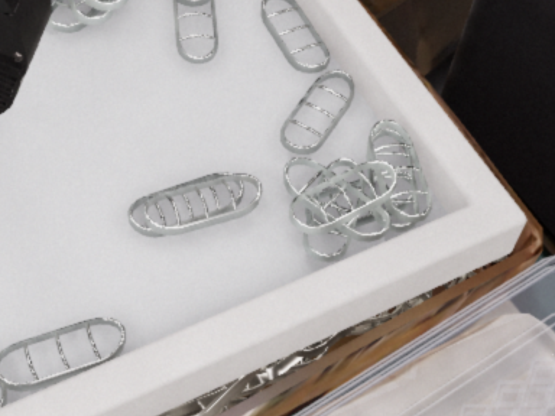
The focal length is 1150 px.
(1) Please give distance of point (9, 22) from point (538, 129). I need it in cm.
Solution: 53.1 cm.
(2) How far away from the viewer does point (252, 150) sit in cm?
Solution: 54.0 cm.
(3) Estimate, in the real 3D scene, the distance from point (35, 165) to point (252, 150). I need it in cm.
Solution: 10.0 cm.
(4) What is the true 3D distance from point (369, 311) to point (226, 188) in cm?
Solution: 8.6 cm.
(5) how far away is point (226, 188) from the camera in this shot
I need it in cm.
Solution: 52.7 cm.
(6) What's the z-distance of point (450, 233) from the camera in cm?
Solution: 50.2 cm.
